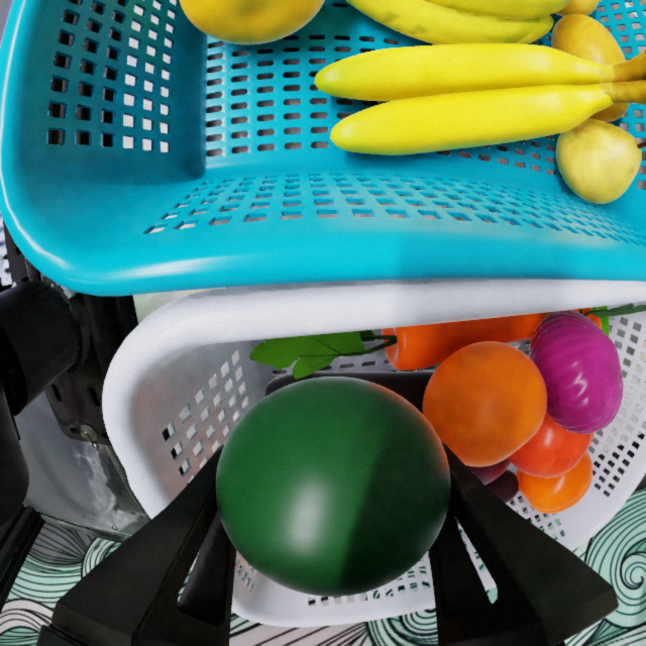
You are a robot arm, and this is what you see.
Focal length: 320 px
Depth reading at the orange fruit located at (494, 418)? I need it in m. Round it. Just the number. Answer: 0.12
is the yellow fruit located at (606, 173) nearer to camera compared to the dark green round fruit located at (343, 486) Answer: no
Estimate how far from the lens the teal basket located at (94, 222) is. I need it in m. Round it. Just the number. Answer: 0.08
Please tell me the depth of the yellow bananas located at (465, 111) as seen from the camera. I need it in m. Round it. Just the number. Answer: 0.12
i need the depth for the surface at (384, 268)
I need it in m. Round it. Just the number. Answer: 0.07
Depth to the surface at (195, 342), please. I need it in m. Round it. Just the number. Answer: 0.08
